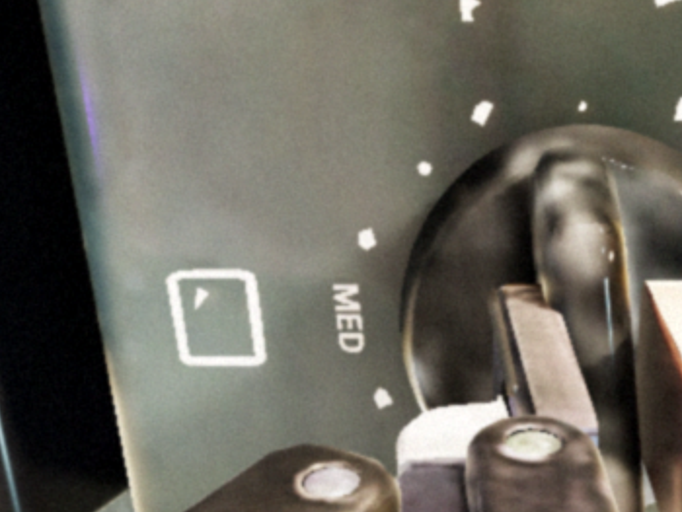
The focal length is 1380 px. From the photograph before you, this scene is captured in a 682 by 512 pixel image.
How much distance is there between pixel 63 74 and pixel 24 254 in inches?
3.76

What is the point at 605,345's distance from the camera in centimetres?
15.5

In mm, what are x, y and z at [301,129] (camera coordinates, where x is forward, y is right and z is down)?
(184, -5, -17)

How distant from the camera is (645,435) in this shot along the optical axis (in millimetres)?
163

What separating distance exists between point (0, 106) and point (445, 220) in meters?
0.12

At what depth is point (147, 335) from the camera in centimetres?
19.9

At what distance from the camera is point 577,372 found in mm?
141

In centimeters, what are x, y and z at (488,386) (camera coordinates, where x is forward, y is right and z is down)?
(18.4, 2.0, 1.7)

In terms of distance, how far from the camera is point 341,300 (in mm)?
190

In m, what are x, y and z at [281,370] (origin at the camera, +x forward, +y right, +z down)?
(0.196, -0.008, 0.016)

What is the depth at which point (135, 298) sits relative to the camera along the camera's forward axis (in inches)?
7.77

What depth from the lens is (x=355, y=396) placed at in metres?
0.20

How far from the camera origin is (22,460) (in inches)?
11.10

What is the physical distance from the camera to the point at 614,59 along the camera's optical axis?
172mm

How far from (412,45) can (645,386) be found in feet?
0.17
